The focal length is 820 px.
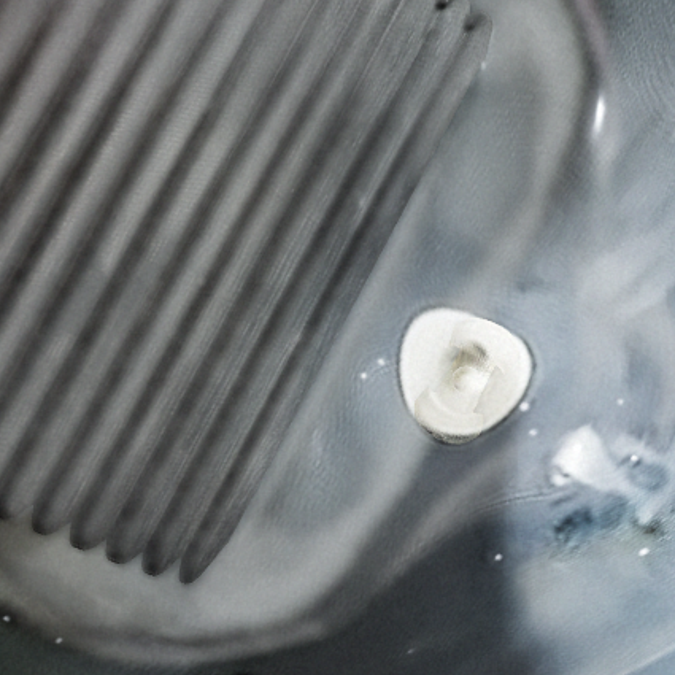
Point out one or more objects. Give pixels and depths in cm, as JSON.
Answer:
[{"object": "white drain plug", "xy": [466, 383], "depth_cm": 40.1}]

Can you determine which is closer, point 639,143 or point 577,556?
point 577,556

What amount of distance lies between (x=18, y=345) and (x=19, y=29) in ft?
0.47

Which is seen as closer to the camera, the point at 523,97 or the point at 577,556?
the point at 577,556

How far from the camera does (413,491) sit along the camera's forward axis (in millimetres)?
404

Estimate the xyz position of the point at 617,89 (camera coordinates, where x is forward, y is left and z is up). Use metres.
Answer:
(0.403, -0.137, 0.121)

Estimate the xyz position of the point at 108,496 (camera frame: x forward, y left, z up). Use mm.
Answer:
(374, 103, -72)

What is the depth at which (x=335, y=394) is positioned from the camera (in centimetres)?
39.7

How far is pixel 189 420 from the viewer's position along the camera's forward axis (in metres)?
0.38

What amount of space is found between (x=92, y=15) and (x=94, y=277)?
0.12 metres

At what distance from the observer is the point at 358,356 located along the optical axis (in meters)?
0.40

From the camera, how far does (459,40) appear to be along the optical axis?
405 mm

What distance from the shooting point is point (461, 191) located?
0.41 m

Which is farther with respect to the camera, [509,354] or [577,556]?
[509,354]

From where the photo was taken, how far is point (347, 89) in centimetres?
39.8

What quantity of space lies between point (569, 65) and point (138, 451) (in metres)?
0.28

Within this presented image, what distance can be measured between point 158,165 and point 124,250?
41mm

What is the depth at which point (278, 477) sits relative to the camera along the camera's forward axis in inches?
15.36
